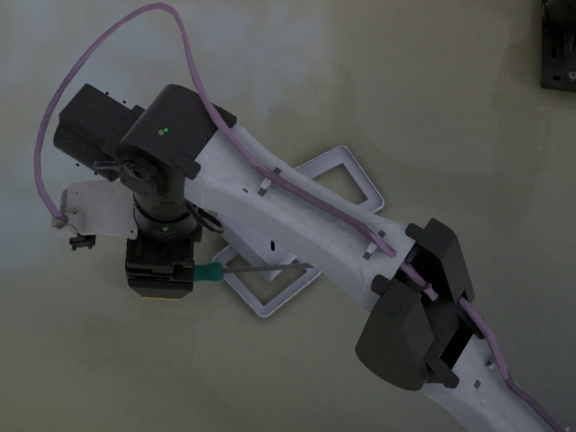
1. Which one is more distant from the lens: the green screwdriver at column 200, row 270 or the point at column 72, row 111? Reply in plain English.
The green screwdriver at column 200, row 270 is the farther one.
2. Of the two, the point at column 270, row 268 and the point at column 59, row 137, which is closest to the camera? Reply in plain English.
Looks like the point at column 59, row 137.
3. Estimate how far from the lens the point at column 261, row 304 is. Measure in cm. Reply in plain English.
Depth: 133.7 cm.
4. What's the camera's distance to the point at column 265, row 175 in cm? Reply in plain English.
Approximately 97.9 cm.
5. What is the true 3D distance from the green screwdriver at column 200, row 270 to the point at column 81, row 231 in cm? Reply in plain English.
Around 18.6 cm.
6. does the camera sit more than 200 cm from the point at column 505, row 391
No.
